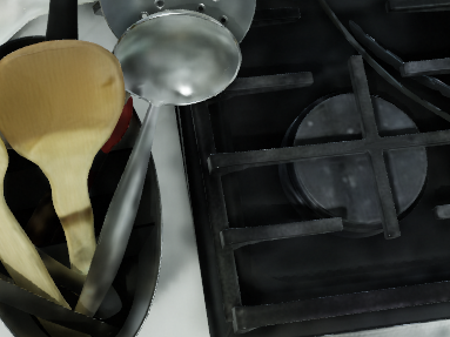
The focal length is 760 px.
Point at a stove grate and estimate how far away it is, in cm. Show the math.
Pixel: (361, 301)
Edge pixels: (353, 56), (395, 307)
Size in the image = √((395 - 353)² + (307 - 56)²) = 254 px
Real size ≈ 20.1 cm
Depth = focal length · real size / size in the image = 760 · 20.1 / 254 = 60.1 cm
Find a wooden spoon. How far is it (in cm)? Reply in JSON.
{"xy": [52, 91], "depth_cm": 33.1}
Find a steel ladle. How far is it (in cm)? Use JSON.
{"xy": [166, 45], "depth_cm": 41.3}
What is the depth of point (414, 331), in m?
0.58
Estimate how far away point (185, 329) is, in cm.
58.0
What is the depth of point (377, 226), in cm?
61.5
